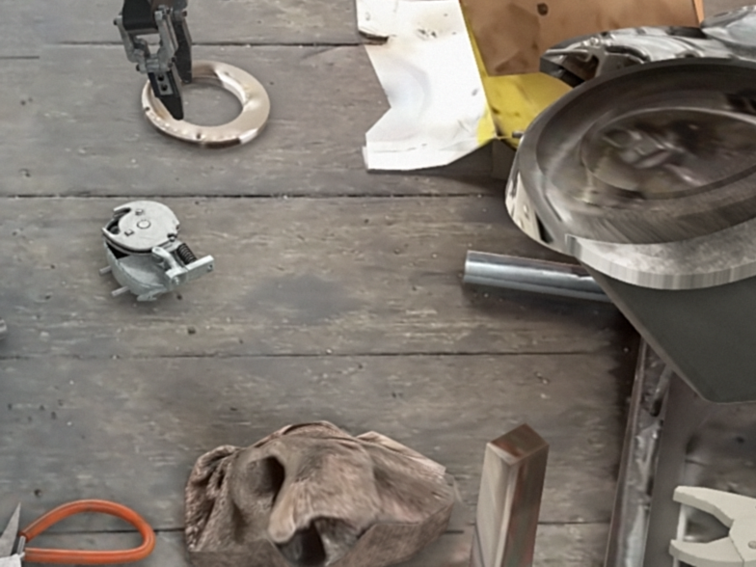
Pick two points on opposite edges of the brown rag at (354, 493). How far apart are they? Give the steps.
Real size ~ 19.8 cm
Opposite edges: (185, 493), (454, 493)
Apparent size = 454 - 185 = 269 px
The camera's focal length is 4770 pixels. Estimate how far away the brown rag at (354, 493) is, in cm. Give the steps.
Distance = focal length * real size / apparent size = 4770 * 19.8 / 269 = 351.1 cm
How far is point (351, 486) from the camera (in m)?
3.46
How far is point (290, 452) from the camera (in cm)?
349.0
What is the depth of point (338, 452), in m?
3.48
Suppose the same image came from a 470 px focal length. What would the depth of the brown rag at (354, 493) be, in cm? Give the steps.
Distance = focal length * real size / apparent size = 470 * 19.8 / 269 = 34.6 cm
